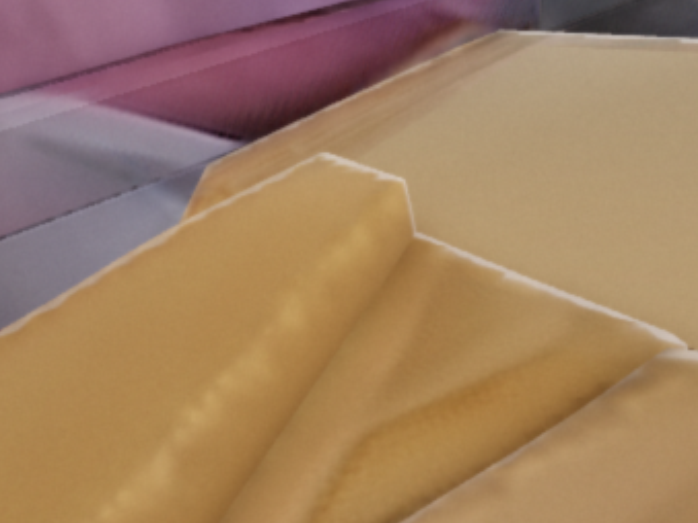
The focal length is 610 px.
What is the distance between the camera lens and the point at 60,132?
14.28 inches

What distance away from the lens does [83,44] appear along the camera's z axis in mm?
369

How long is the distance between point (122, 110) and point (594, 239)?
0.285 m

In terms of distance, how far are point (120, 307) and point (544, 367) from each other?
0.127 metres

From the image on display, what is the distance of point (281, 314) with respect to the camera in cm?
15.8

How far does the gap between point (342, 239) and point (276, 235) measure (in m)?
0.028

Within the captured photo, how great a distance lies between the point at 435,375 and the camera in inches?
6.61

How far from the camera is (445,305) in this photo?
198 millimetres

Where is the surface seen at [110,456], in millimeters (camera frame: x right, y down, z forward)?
(-48, 39, 117)

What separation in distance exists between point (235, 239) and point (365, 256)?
1.92 inches

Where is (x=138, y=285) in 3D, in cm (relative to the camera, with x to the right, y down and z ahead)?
(-7.0, 0.8, 20.1)

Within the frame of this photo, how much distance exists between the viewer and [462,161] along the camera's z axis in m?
0.309

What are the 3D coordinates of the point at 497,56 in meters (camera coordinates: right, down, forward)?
(0.108, -0.147, 0.481)

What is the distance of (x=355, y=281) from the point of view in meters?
0.194

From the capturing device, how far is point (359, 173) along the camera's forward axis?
259mm

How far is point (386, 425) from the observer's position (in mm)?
151

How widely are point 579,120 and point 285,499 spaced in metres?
0.272
